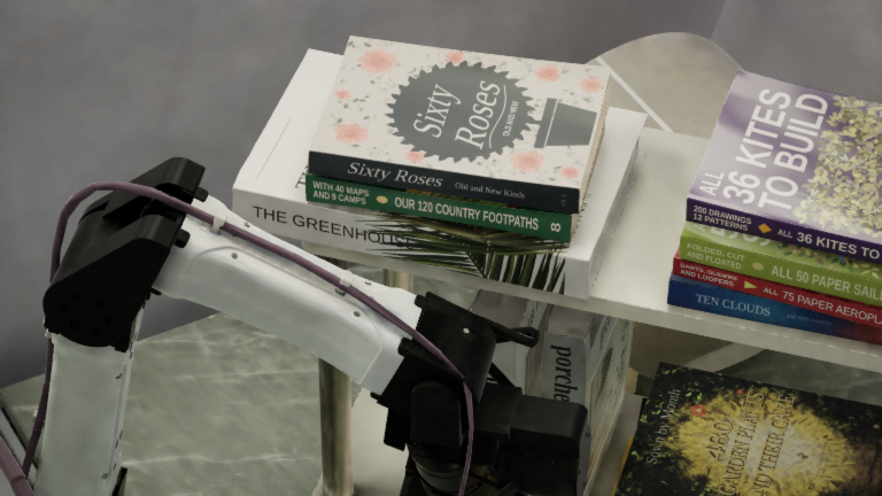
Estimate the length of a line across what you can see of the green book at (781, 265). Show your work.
True span ≈ 2.8 cm
Opposite edges: (778, 282), (787, 243)
Apparent span = √((787 − 778)² + (282 − 243)²) = 40 px
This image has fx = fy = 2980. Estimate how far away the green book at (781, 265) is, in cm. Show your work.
Depth = focal length × true span / apparent span = 2980 × 2.8 / 40 = 208.6 cm
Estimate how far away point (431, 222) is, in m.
2.139
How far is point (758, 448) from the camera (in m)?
2.321
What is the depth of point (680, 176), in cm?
223.5
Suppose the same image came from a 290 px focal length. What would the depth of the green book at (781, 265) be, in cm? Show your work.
Depth = focal length × true span / apparent span = 290 × 2.8 / 40 = 20.3 cm
